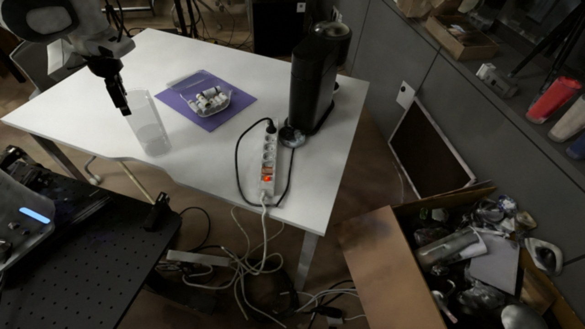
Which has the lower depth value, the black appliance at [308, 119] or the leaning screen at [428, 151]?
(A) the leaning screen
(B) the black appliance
(B)
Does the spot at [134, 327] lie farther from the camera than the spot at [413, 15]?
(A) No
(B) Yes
(A)
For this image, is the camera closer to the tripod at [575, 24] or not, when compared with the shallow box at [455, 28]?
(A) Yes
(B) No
(A)
